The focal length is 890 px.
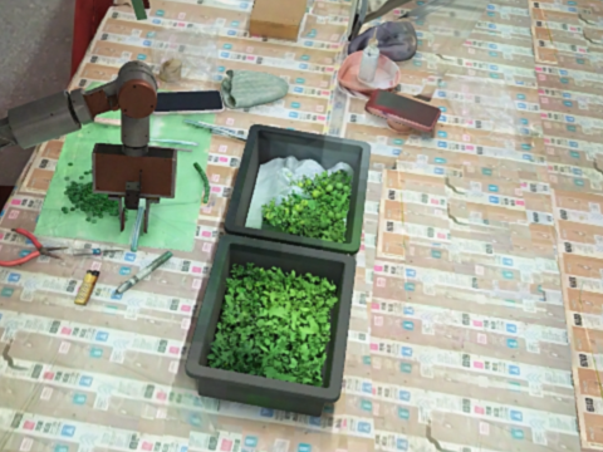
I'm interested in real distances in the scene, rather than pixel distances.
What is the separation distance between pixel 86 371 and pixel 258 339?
0.968ft

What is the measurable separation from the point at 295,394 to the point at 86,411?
0.343 meters

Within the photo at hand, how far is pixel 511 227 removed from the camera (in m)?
1.849

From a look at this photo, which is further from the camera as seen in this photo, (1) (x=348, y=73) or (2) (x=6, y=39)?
(2) (x=6, y=39)

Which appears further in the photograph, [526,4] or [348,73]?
[526,4]

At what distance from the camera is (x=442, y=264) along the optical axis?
1.752m

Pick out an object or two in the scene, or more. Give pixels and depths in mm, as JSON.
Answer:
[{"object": "white squeeze bottle", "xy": [368, 77], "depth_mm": 2133}, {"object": "dark grey bin", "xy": [329, 153], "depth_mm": 1851}, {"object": "crumpled white liner", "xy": [268, 173], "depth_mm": 1859}]

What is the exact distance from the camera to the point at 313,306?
157.7 centimetres

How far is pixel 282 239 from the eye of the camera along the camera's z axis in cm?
161.9

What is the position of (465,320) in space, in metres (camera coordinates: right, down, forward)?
(0.302, 0.175, 1.655)

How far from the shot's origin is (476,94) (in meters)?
2.168

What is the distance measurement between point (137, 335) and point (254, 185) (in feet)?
1.478

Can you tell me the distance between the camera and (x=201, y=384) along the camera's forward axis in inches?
56.70

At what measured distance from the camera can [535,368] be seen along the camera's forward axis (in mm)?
1595

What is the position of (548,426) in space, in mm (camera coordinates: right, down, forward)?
(415, 337, 1510)

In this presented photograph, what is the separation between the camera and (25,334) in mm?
1517

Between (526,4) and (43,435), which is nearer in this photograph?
(43,435)

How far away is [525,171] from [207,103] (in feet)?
2.362
